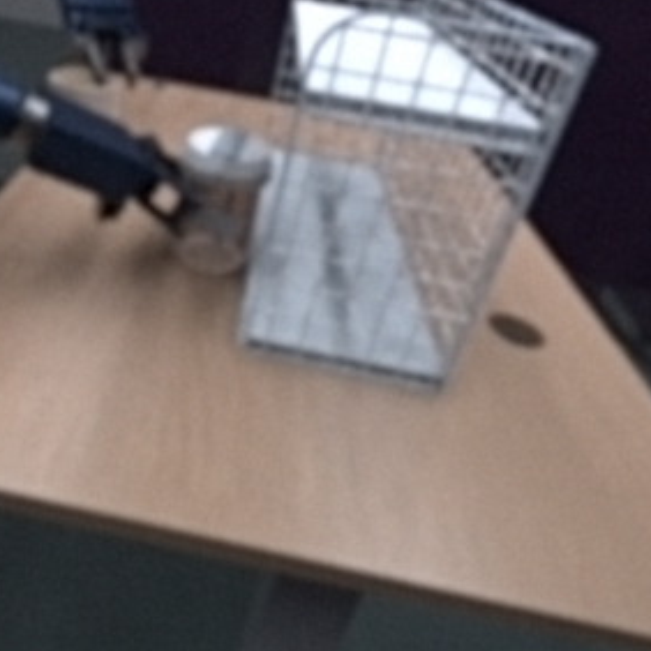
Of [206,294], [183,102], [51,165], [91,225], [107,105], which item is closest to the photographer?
[51,165]

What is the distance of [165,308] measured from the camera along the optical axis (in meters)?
0.474

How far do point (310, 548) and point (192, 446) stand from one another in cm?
8.5

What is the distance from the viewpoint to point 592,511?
44.3 cm

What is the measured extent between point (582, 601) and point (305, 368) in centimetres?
19.5

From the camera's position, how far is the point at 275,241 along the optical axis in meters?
0.577

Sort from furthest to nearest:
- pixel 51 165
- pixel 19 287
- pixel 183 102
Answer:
pixel 183 102 > pixel 19 287 > pixel 51 165

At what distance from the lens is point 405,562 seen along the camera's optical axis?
0.371m

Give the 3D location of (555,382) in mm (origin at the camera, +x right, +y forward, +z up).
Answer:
(168, 541, -34)

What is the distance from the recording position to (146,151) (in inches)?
18.24

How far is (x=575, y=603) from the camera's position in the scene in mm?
388

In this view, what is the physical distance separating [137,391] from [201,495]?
8.4 cm

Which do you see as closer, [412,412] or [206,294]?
[412,412]

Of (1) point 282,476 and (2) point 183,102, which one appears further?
(2) point 183,102

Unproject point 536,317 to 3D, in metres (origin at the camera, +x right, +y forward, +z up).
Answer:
(0.181, 0.614, 0.017)

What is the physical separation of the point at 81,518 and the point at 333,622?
0.776ft

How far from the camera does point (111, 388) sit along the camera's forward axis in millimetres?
395

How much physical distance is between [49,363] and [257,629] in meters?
0.264

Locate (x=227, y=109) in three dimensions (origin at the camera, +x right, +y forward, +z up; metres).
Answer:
(-0.155, 0.893, 0.341)

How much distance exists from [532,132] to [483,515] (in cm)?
22.7

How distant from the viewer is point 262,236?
22.71 inches

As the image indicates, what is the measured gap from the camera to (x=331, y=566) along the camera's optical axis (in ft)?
1.173
